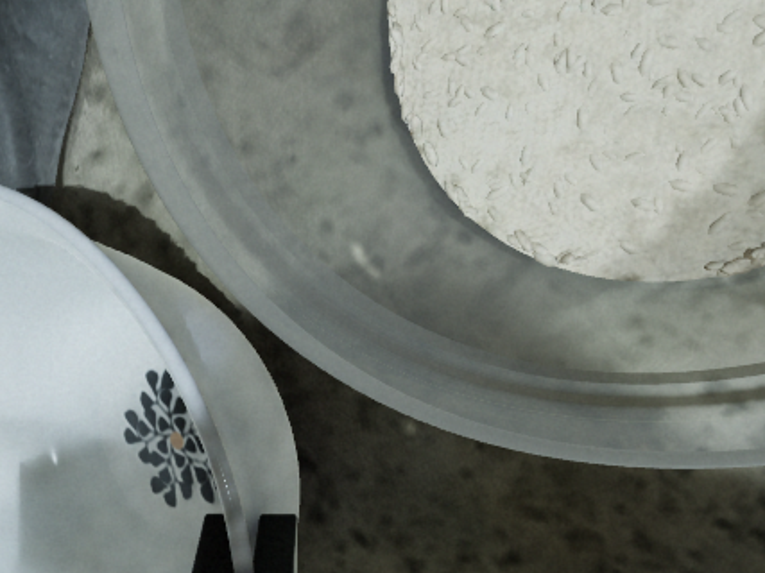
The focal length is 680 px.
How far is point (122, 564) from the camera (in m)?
0.215
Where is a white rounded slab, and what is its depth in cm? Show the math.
Location: (491, 171)
Edges: (461, 100), (519, 191)
Size in pixels = √((519 - 461)² + (191 - 100)²) = 108 px
Real size ≈ 2.2 cm
Depth = focal length · real size / size in pixels = 680 · 2.2 / 108 = 13.9 cm
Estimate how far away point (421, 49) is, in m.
0.139
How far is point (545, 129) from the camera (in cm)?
12.8
